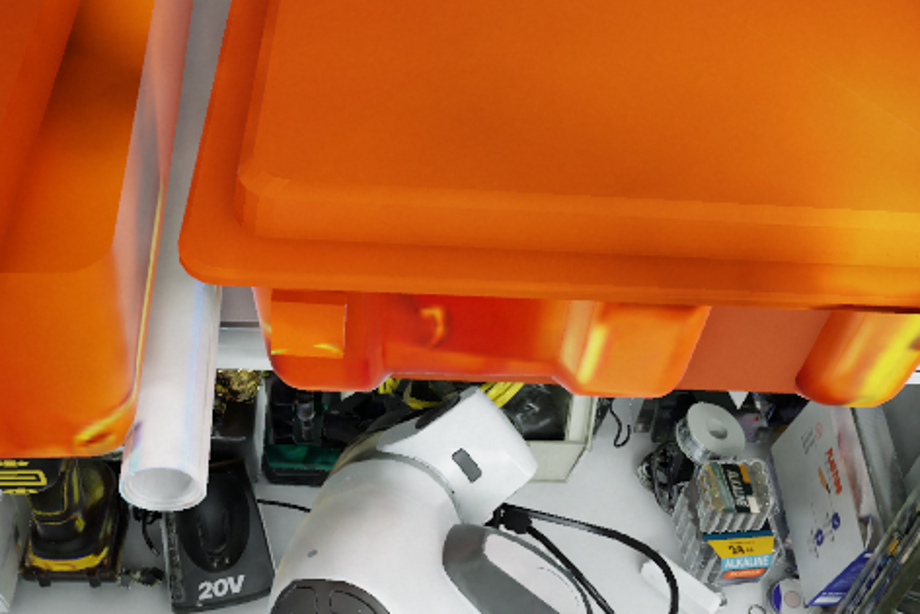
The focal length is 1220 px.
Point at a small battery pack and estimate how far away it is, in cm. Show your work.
Position in the image: (747, 492)
Edge pixels: (731, 460), (736, 530)
Size in pixels = √((736 - 731)² + (530 - 460)²) = 70 px
Physical size ≈ 6.0 cm
Depth = focal length · physical size / size in pixels = 1220 · 6.0 / 70 = 104.6 cm
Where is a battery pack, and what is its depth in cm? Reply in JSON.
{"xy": [739, 562], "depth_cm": 101.3}
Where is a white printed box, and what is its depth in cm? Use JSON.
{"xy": [823, 447], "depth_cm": 100.2}
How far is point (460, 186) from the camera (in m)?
0.499
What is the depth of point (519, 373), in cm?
60.7
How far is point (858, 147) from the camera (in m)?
0.547
